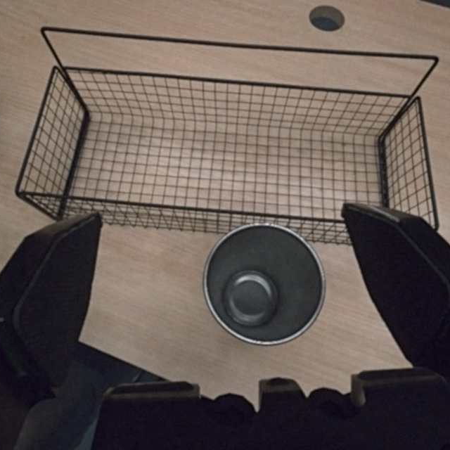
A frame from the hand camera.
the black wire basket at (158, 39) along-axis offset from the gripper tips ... 23.8 cm
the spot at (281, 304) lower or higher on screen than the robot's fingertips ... lower
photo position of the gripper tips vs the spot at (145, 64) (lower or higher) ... lower
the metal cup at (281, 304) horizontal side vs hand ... right
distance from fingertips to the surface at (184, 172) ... 27.1 cm
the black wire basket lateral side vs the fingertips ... left
